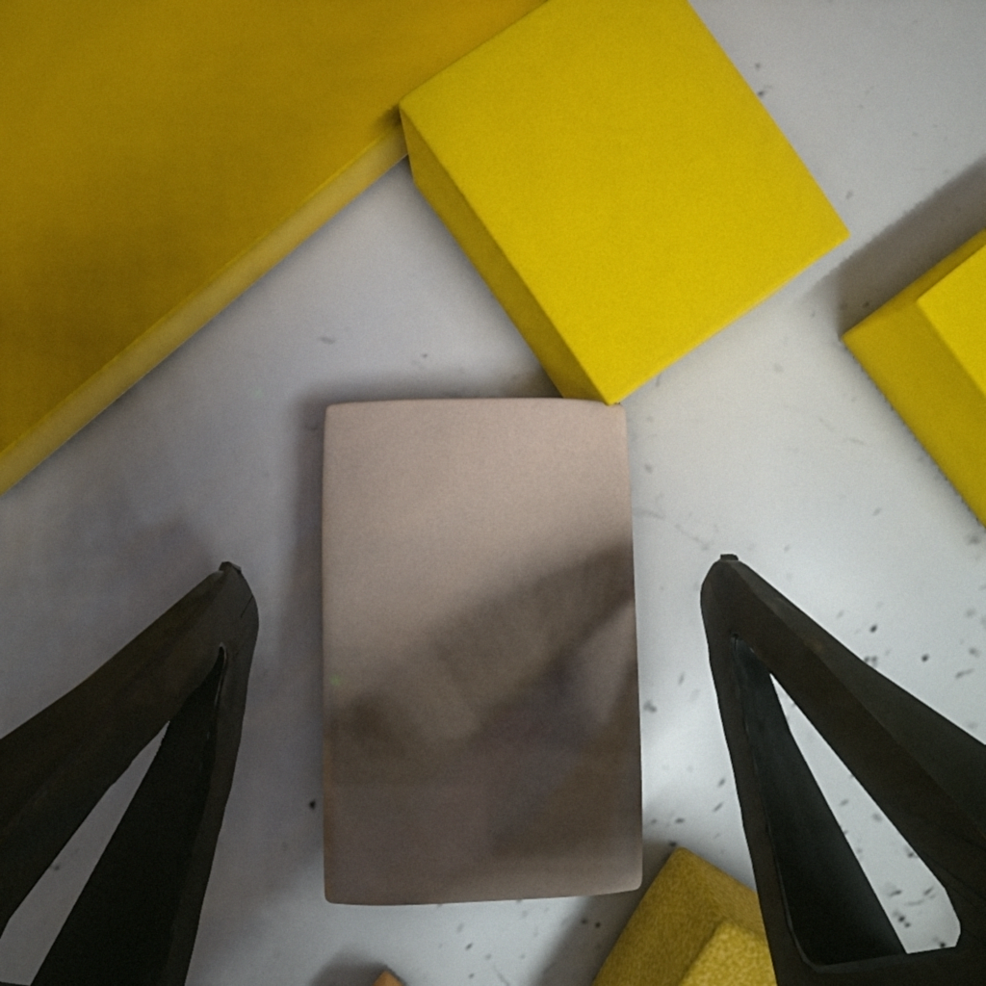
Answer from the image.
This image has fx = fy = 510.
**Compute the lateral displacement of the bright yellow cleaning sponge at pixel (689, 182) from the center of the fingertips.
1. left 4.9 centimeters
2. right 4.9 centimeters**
2

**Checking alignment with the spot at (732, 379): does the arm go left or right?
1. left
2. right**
2

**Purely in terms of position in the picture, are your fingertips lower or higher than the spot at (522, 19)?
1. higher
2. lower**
2

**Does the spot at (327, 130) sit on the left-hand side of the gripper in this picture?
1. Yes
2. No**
1

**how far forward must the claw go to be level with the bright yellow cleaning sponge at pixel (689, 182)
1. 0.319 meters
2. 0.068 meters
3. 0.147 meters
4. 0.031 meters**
2

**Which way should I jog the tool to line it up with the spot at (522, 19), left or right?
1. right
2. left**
1

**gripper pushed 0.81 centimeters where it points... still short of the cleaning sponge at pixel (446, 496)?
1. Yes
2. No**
1

